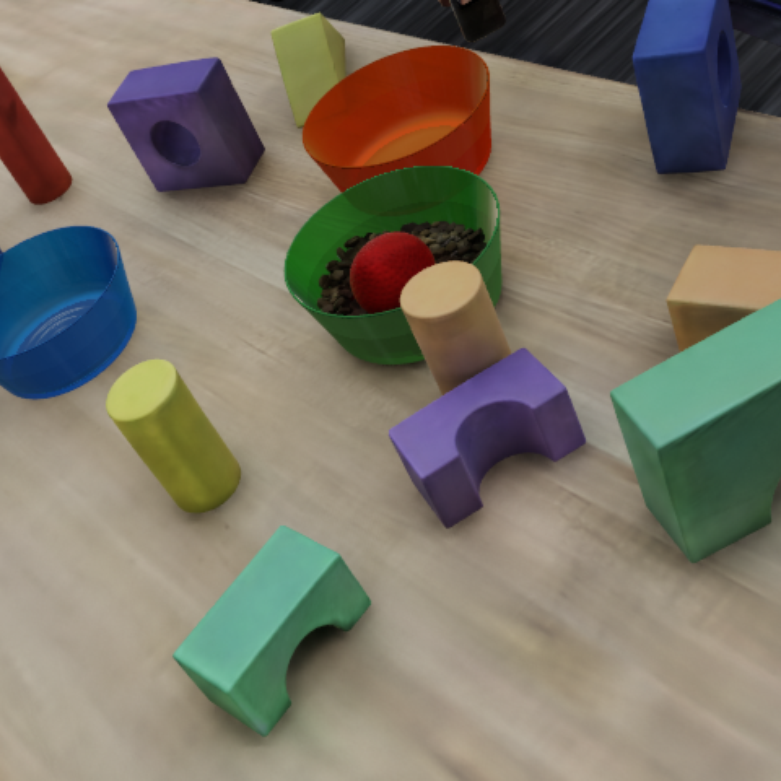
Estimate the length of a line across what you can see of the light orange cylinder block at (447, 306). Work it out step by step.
Physical span ≈ 5.4 cm
Opposite edges: (429, 266), (478, 372)
Span in the image = √((478 − 429)² + (372 − 266)²) = 117 px
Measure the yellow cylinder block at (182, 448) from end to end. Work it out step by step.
Physical span ≈ 8.4 cm
Opposite edges: (127, 371), (222, 504)
Span in the image = √((222 − 127)² + (504 − 371)²) = 163 px
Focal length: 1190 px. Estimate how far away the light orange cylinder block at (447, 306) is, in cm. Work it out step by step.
Depth = focal length × physical span ÷ span in the image = 1190 × 5.4 ÷ 117 = 54.9 cm
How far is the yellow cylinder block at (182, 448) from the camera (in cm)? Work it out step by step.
Depth = focal length × physical span ÷ span in the image = 1190 × 8.4 ÷ 163 = 61.3 cm
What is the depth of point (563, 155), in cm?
70.3
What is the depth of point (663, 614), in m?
0.47
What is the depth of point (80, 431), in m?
0.69
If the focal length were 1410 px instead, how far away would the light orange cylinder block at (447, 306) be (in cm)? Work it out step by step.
Depth = focal length × physical span ÷ span in the image = 1410 × 5.4 ÷ 117 = 65.1 cm
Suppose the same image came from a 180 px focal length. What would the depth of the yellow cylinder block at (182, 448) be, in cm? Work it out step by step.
Depth = focal length × physical span ÷ span in the image = 180 × 8.4 ÷ 163 = 9.3 cm
